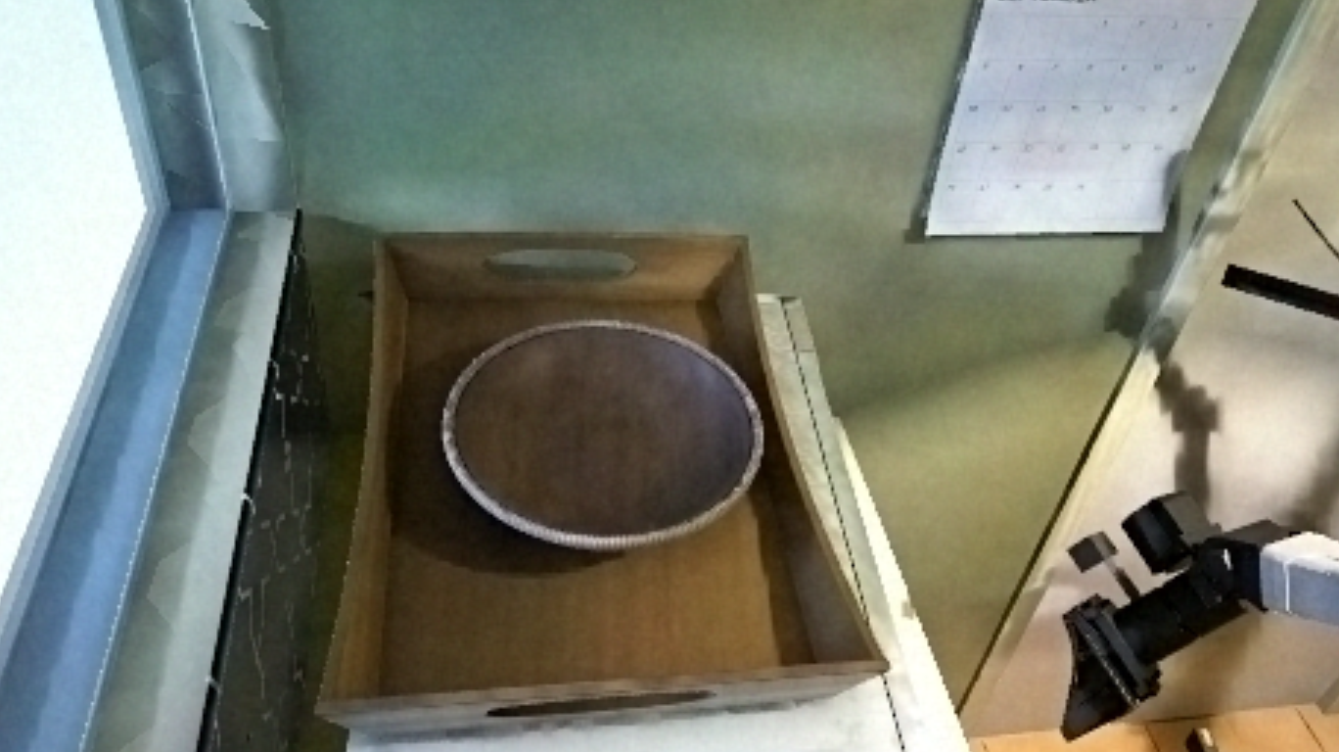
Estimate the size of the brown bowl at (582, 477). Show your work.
True size ≈ 25.1 cm
Edge pixels: (443, 421), (762, 448)
Size in the image = √((762 - 443)² + (448 - 421)²) = 320 px
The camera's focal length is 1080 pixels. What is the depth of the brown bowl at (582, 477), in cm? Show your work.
Distance from the camera = focal length × true size / size in the image = 1080 × 25.1 / 320 = 84.7 cm
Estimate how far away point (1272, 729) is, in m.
2.231
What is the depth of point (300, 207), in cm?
110.1
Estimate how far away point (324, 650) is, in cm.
108.5
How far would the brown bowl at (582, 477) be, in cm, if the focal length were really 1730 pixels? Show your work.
Distance from the camera = focal length × true size / size in the image = 1730 × 25.1 / 320 = 135.7 cm
